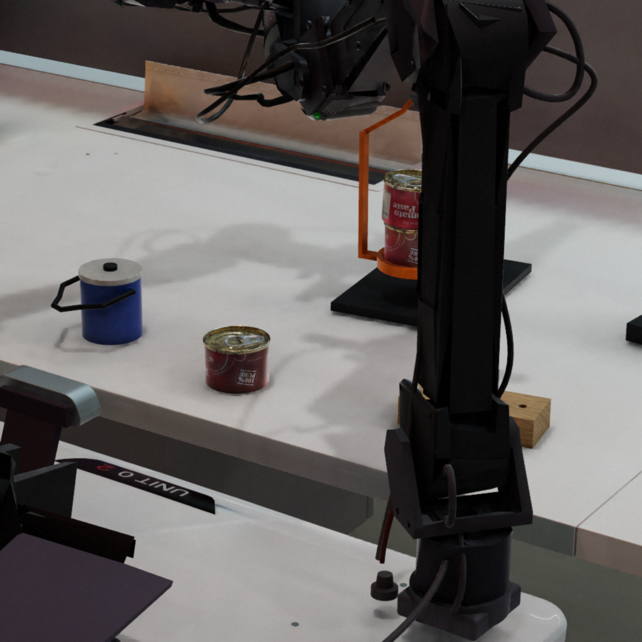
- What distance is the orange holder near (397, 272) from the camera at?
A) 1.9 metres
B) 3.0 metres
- A
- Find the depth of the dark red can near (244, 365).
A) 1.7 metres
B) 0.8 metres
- A
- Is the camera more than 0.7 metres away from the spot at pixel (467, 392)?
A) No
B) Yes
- B
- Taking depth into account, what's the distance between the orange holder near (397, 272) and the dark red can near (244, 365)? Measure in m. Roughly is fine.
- 0.2 metres
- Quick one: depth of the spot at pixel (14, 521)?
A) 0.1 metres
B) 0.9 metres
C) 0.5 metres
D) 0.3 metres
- B
